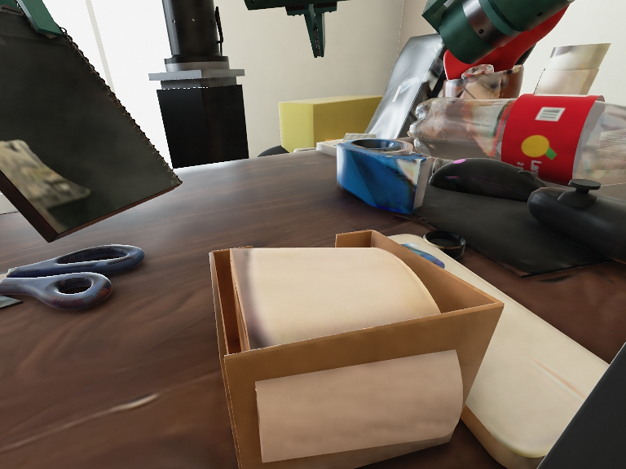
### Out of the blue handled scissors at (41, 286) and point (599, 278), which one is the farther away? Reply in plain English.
Of the blue handled scissors at (41, 286) and point (599, 278), the one with the larger depth is point (599, 278).

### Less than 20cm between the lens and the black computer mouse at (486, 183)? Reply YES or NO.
NO

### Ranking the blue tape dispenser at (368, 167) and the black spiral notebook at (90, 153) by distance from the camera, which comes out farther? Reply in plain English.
Checking the blue tape dispenser at (368, 167) against the black spiral notebook at (90, 153), the farther from the camera turns out to be the blue tape dispenser.

